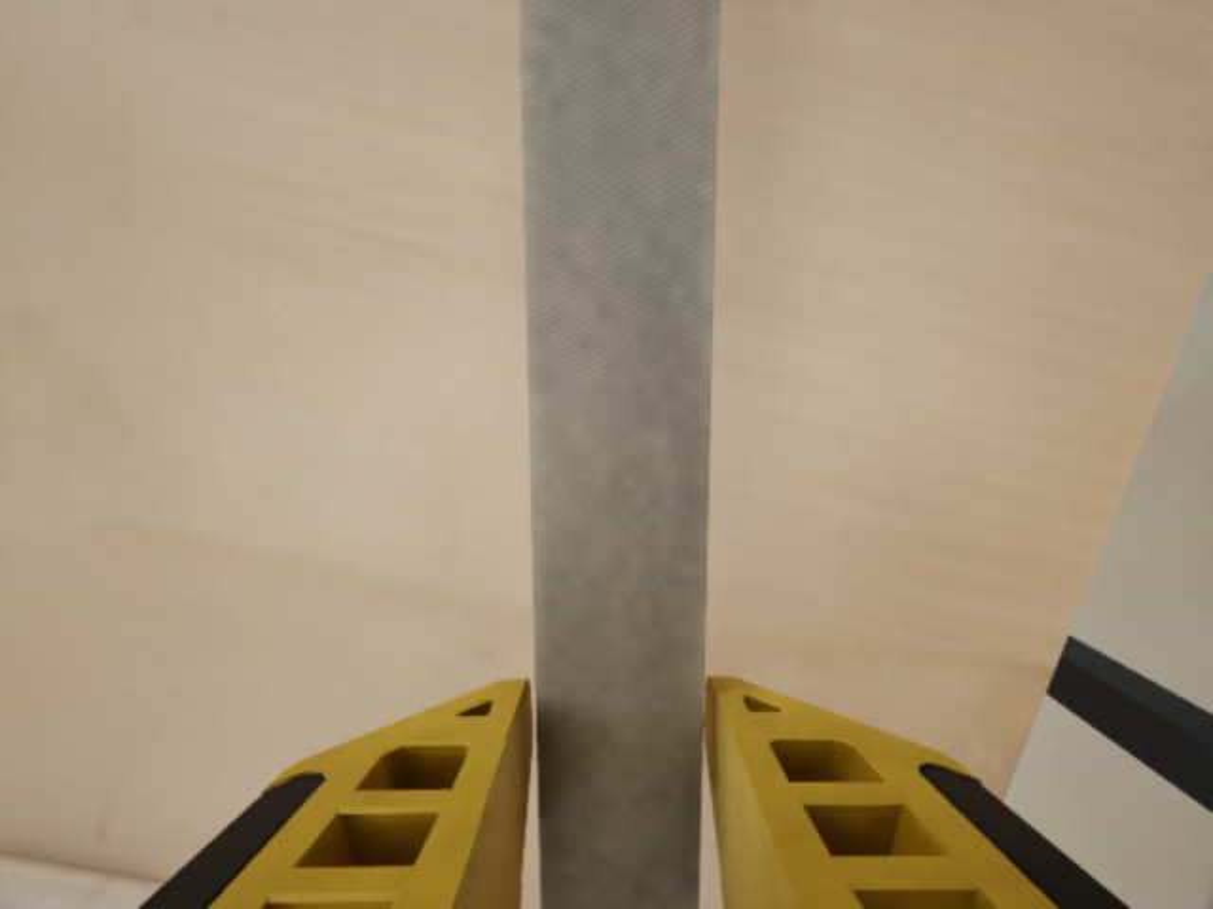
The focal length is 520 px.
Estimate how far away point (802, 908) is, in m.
0.041
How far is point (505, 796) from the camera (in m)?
0.065
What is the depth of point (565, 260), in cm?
7.1
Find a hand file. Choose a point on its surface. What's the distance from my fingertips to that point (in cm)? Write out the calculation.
Where the fingertips would meet: at (618, 695), depth ≈ 9.0 cm
Hand file: at (611, 561), depth ≈ 7.6 cm
Forward = object depth - fingertip depth = 7.6 - 9.0 = -1.4 cm
Right of the fingertips ≈ -0.1 cm
Down from the fingertips ≈ -2.6 cm
Distance = sqrt(forward^2 + right^2 + down^2) = sqrt((-1.4)^2 + (-0.1)^2 + (-2.6)^2) = 3.0 cm
